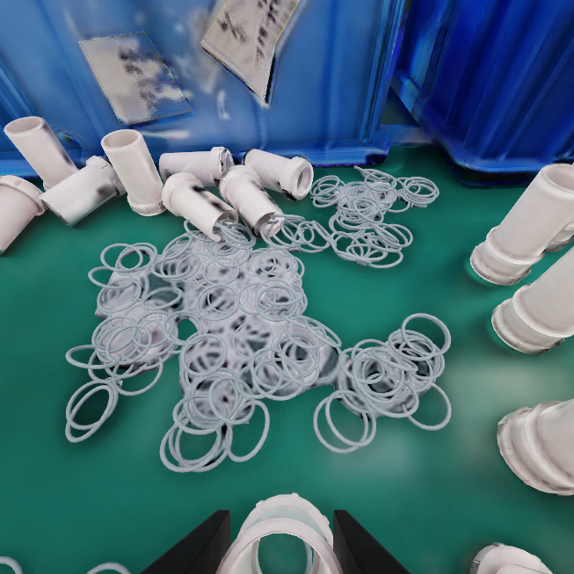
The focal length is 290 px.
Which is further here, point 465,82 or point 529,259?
point 465,82

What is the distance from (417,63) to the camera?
0.32 metres

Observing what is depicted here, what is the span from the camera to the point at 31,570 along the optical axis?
0.343 feet

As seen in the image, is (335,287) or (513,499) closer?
(513,499)

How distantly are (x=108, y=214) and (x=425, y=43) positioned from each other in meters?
0.34

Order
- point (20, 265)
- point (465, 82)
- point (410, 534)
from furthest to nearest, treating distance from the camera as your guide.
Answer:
point (465, 82)
point (20, 265)
point (410, 534)

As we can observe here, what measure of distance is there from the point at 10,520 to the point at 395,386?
6.58 inches

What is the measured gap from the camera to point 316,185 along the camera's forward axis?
0.24 m

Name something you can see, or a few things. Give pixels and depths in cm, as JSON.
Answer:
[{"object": "white fitting", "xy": [13, 192], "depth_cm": 20.0}]

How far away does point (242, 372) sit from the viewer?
14.2 centimetres

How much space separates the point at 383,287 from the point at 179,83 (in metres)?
0.20

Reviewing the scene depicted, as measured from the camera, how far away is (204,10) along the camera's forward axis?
0.18 meters

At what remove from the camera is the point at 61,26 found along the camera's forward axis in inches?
7.25

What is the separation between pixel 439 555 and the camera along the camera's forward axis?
10.3 cm

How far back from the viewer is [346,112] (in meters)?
0.23

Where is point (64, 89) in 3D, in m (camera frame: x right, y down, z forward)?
(-0.155, -0.137, 0.210)

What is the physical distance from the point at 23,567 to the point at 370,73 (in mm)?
309

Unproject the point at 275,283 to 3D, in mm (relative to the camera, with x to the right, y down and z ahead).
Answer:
(-7, -2, 175)
